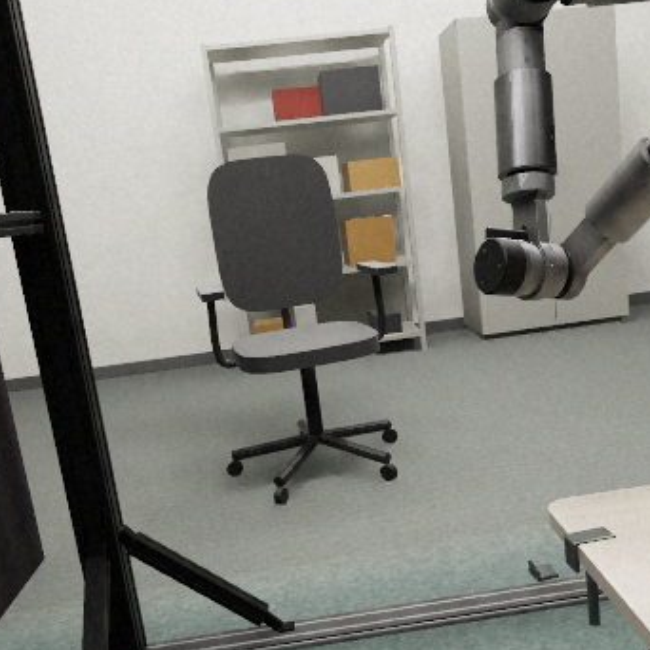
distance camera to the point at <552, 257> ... 789 mm
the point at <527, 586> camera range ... 1678 mm
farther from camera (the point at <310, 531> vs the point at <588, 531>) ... the point at <310, 531>
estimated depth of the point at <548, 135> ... 811 mm
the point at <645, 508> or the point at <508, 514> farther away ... the point at <508, 514>
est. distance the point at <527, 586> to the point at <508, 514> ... 426 mm
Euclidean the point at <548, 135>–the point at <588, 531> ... 424 mm
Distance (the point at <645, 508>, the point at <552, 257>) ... 275 mm
